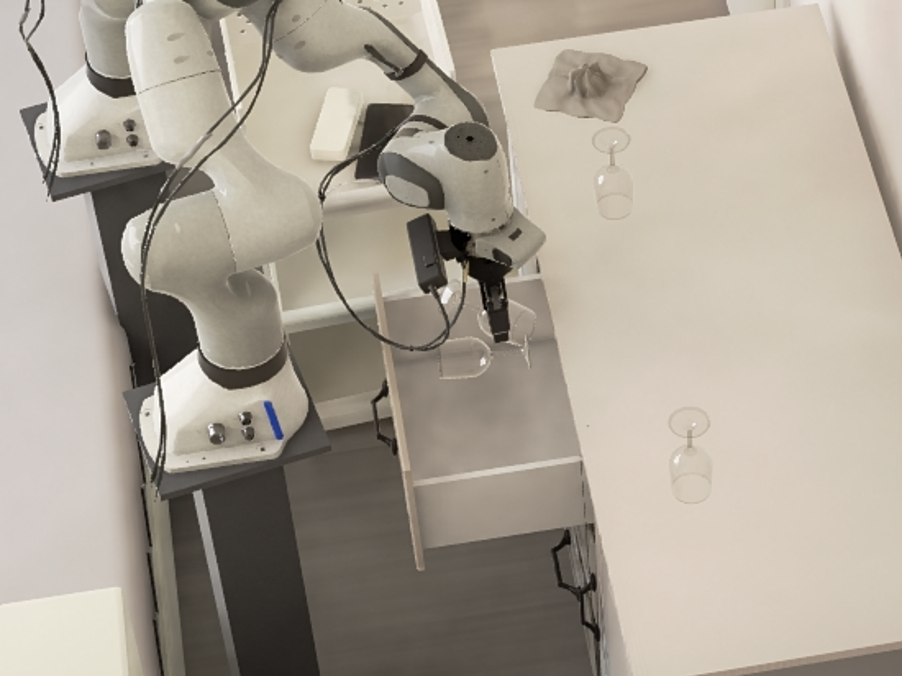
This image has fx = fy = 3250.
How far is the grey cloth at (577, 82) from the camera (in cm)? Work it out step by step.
Actual span ~ 13.1 cm
Endpoints: (547, 76), (632, 94)
Apparent span = sqrt((632 - 547)**2 + (94 - 76)**2) = 87 px
Distance from the camera = focal length * actual span / apparent span = 3250 * 13.1 / 87 = 489.4 cm
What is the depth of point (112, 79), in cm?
461.4
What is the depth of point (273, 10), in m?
4.129
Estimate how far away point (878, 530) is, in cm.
415.8
